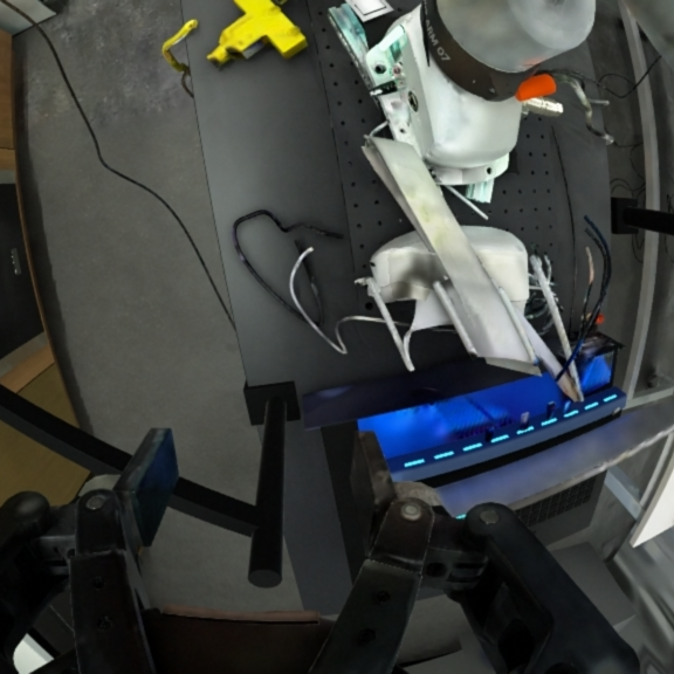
How much should the claw move across and up or down to aim at the yellow t-shaped block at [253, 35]? In mm, please.
32 to the left, then 302 up
Are the jaws nearer the point at [393, 238] or the white headset at [485, 269]?
white headset at [485, 269]
Estimate how far the point at [283, 69] sits to the left or right of the gripper tips. In mm, please.
3 to the right
gripper pushed 100 mm where it points... still short of the yellow t-shaped block? (Y/N)
Y.
If we only count the gripper's forward direction, how far is the point at [283, 69] from the fingertips? In mm, please. Number only.
355
Advance the TCP 130 mm along its approach direction: would it remain short of the point at [376, 266]? (Y/N)
Y.
Is the gripper more to the left than the point at [376, 266] is? (Y/N)
Y.
